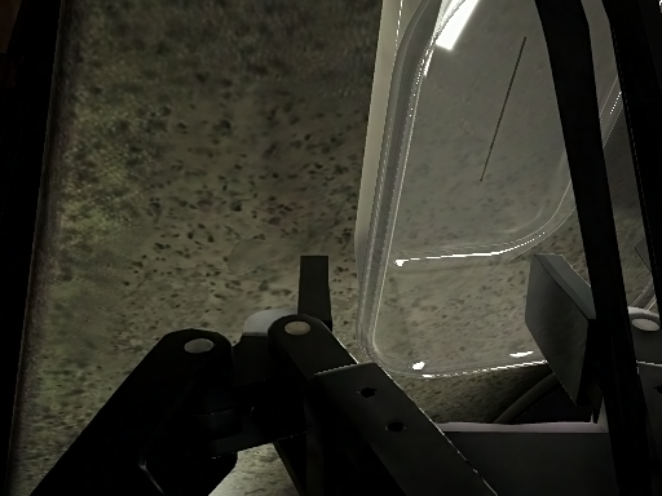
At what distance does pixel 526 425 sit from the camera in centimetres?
10.1

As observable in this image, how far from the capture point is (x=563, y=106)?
4.5 centimetres

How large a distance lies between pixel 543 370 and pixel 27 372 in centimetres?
31.9

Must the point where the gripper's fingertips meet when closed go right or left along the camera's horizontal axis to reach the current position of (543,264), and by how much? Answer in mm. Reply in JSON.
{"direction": "right", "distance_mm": 28}

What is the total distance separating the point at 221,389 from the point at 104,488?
0.112ft

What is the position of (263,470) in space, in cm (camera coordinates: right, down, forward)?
(-5.0, 16.5, 46.6)

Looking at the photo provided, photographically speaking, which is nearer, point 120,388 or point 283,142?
point 120,388

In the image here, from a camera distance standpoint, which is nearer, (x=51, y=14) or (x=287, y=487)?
(x=287, y=487)

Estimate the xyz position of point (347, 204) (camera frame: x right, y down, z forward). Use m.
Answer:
(0.007, -0.019, 0.277)

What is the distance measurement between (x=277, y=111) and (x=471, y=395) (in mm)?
281

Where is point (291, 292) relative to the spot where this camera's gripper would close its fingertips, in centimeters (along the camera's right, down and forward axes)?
(-4.6, 1.3, 14.3)

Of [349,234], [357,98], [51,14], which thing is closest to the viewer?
[357,98]

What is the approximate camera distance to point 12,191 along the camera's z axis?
2.116ft

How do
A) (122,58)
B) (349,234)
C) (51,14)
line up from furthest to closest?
(51,14) > (349,234) > (122,58)

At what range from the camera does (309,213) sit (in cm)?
27.7

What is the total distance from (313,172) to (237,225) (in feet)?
0.139

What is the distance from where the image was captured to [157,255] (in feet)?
0.913

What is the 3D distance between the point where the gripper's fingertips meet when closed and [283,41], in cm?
9.8

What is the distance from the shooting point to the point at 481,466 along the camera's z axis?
0.297ft

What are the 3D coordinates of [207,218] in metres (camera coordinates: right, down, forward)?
(-0.053, -0.012, 0.268)

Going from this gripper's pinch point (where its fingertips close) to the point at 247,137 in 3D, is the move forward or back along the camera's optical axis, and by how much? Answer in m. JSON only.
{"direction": "forward", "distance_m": 0.068}

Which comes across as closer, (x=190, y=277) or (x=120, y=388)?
(x=120, y=388)

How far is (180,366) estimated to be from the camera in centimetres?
10.9

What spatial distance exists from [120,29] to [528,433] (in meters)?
0.172

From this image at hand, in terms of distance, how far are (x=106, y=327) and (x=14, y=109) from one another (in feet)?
1.784

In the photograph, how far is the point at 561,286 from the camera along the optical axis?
14.7cm

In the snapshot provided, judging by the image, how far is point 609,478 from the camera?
88 millimetres
